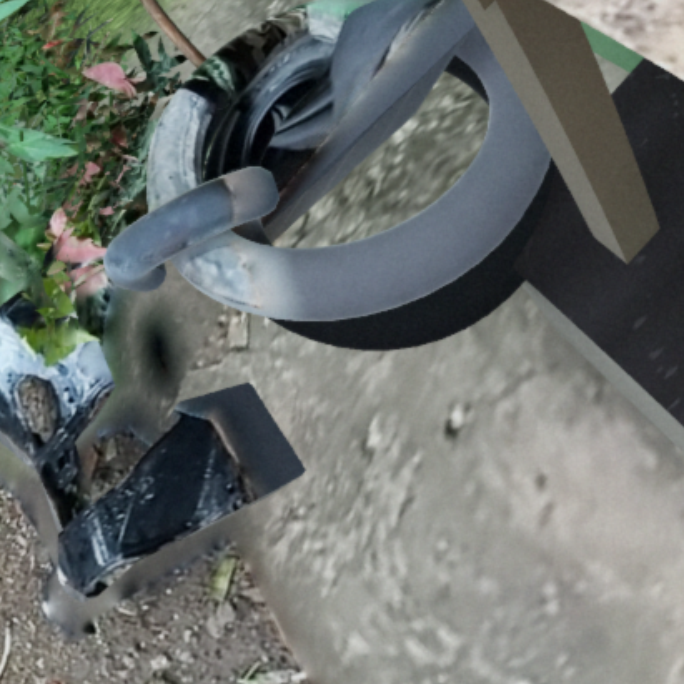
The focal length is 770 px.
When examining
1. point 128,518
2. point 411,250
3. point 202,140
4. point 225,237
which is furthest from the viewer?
point 128,518

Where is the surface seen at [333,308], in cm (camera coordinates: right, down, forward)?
(-0.8, -3.1, 72.3)

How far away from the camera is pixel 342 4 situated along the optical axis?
917 millimetres

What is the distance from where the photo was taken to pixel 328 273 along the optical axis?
0.71 m

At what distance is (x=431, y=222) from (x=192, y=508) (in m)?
0.55

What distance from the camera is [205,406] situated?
110.4 centimetres

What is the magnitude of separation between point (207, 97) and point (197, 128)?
47 mm

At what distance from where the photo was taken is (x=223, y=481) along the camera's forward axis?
40.55 inches

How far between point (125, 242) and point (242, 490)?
40.3 centimetres

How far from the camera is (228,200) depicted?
2.312 feet

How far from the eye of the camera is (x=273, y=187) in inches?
27.85

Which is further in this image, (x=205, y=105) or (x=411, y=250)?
(x=205, y=105)

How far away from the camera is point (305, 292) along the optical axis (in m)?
0.72

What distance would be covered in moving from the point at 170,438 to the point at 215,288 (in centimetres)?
40.1

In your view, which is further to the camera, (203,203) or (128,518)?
(128,518)

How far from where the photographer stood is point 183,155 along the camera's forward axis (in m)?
0.86

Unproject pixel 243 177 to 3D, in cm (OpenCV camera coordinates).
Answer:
(-9.2, -15.4, 70.6)
